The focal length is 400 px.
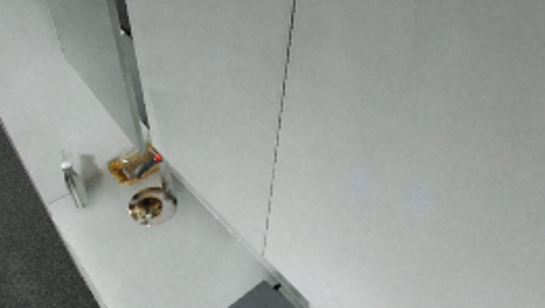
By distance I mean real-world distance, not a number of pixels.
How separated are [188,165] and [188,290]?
0.707 metres

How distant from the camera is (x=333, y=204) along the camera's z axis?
0.599 metres

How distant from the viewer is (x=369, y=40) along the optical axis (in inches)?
17.27

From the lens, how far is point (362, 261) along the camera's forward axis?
0.608 m

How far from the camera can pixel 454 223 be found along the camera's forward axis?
46.5 cm

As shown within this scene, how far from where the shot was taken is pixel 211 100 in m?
0.722

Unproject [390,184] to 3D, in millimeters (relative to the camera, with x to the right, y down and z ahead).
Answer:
(122, 40, 505)

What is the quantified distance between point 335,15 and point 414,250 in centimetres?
28.9

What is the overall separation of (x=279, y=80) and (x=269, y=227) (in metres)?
0.322

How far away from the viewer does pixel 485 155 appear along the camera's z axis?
0.408 metres

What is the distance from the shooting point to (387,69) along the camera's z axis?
0.439 m

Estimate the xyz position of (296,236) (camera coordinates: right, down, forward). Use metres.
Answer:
(0.026, 0.149, 0.715)

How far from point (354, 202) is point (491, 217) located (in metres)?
0.166

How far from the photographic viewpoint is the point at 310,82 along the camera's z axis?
1.712 ft
